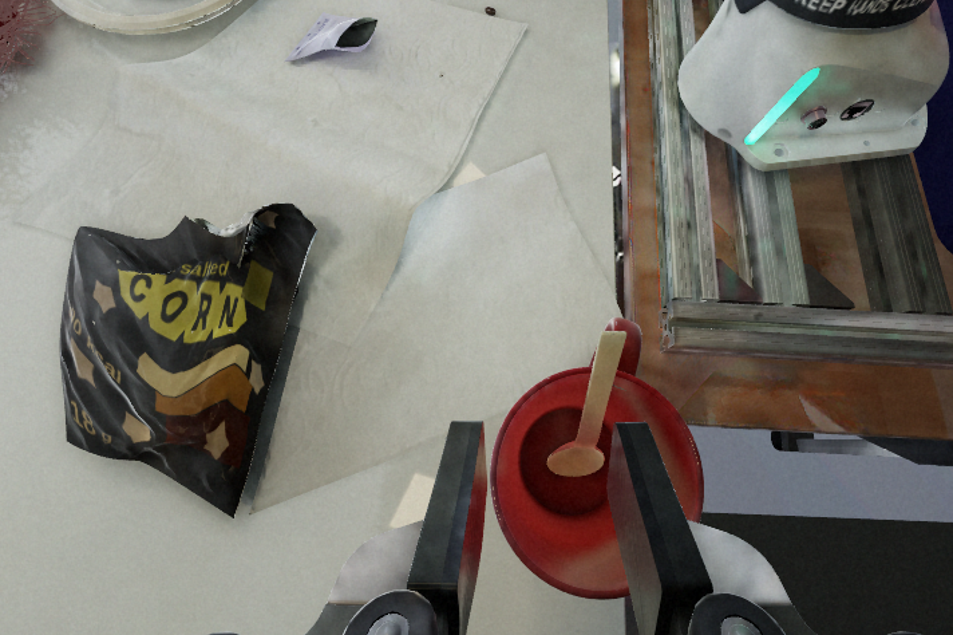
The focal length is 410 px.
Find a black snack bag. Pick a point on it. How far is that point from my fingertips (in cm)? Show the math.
Where the fingertips would meet: pixel (548, 452), depth ~ 9.6 cm
Black snack bag: pixel (177, 398), depth ~ 24.6 cm
Ahead = object depth - fingertip depth = 24.6 - 9.6 = 15.0 cm
Right of the fingertips ~ -21.5 cm
Down from the fingertips ~ 2.3 cm
Straight-line distance = sqrt(ahead**2 + right**2 + down**2) = sqrt(15.0**2 + (-21.5)**2 + 2.3**2) = 26.3 cm
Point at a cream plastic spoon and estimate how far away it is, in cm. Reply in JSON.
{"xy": [598, 390], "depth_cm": 18.4}
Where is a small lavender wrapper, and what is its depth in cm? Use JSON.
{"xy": [320, 38], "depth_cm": 36.6}
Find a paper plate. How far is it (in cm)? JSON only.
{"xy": [165, 30], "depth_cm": 36.6}
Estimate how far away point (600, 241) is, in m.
0.325
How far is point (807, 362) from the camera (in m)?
0.361
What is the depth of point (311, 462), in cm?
27.1
